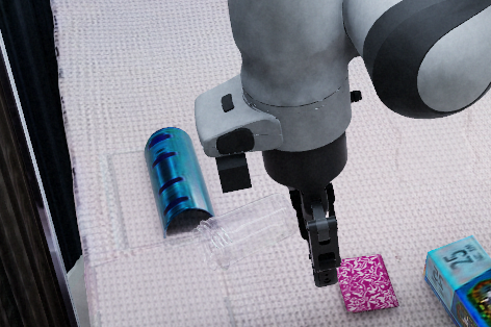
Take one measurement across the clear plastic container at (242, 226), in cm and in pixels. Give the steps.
Real span ≈ 5.7 cm
Opposite edges: (234, 209), (256, 252)
Apparent span = sqrt((256 - 234)^2 + (252 - 209)^2) = 48 px
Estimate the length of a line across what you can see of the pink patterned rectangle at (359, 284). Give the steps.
Real span ≈ 5.6 cm
Opposite edges: (341, 290), (385, 277)
Apparent span = sqrt((385 - 341)^2 + (290 - 277)^2) = 46 px
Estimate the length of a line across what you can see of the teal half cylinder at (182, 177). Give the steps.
Real span ≈ 6.7 cm
Opposite edges: (151, 186), (202, 172)
Apparent span = sqrt((202 - 151)^2 + (186 - 172)^2) = 53 px
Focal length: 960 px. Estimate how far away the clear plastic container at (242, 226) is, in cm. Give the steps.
Distance from the camera = focal length * real span / apparent span = 960 * 5.7 / 48 = 114.0 cm
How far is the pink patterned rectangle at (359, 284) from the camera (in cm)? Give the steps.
Distance from the camera = focal length * real span / apparent span = 960 * 5.6 / 46 = 116.9 cm
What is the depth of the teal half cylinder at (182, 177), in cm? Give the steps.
Distance from the camera = focal length * real span / apparent span = 960 * 6.7 / 53 = 121.4 cm
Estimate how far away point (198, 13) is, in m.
1.540
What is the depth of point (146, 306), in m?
1.101
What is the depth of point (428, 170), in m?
1.266
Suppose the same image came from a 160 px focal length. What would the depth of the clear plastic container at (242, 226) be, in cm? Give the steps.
Distance from the camera = focal length * real span / apparent span = 160 * 5.7 / 48 = 19.0 cm
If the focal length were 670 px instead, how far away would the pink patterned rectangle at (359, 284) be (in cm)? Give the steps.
Distance from the camera = focal length * real span / apparent span = 670 * 5.6 / 46 = 81.6 cm
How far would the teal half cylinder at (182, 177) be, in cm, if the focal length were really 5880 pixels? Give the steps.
Distance from the camera = focal length * real span / apparent span = 5880 * 6.7 / 53 = 743.3 cm
